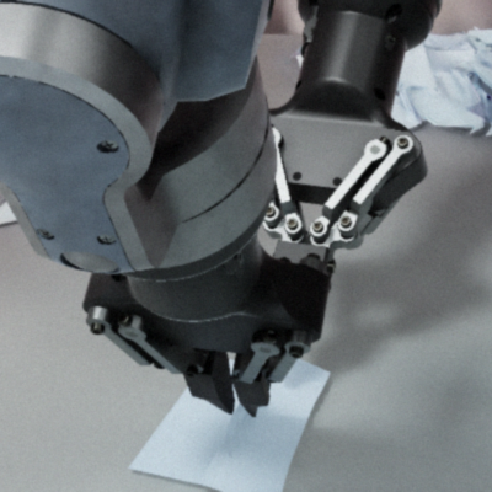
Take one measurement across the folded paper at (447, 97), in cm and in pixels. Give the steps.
Actual span ≈ 5.4 cm
Endpoints: (410, 89), (481, 106)
Span in pixels = √((481 − 410)² + (106 − 89)²) = 73 px
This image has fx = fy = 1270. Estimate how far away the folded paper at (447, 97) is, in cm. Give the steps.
Depth = focal length × actual span ÷ span in pixels = 1270 × 5.4 ÷ 73 = 93.9 cm
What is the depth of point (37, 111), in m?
0.28
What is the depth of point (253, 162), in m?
0.38
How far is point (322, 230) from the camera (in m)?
0.60
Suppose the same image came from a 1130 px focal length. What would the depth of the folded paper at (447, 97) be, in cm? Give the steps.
Depth = focal length × actual span ÷ span in pixels = 1130 × 5.4 ÷ 73 = 83.6 cm
